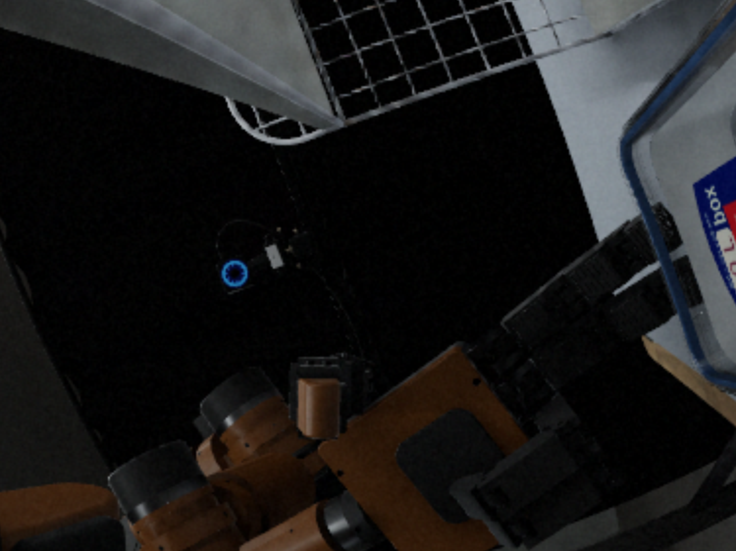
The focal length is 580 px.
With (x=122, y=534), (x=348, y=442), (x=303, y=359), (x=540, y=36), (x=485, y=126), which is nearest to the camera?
(x=122, y=534)

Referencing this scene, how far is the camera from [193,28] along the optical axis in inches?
3.36

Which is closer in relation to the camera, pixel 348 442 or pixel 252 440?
pixel 348 442

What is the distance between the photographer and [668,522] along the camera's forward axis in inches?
49.69

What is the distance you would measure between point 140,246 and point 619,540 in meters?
1.48

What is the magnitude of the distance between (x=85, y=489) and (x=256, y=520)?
1.426 feet

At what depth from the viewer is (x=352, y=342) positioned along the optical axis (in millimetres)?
1189

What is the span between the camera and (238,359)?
1518 mm

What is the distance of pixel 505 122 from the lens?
1378mm

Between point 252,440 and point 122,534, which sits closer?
point 122,534

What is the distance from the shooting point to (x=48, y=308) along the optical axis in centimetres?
150.9

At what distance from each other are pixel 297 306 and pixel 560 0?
119.1cm

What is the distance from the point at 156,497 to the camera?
1.342ft

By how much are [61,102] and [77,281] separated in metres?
0.50

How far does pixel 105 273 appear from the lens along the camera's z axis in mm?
1486

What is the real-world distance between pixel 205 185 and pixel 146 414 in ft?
2.32

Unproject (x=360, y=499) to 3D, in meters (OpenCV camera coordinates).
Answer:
(-0.004, 0.150, 0.367)

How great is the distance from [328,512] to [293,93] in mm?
300

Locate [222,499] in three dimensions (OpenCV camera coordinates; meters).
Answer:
(-0.126, 0.199, 0.475)

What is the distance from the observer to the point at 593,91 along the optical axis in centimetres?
41.3

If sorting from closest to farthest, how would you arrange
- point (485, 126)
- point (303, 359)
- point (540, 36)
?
point (303, 359) < point (540, 36) < point (485, 126)

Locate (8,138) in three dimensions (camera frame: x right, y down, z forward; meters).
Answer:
(-1.019, -0.376, 1.387)

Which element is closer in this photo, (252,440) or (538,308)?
(538,308)
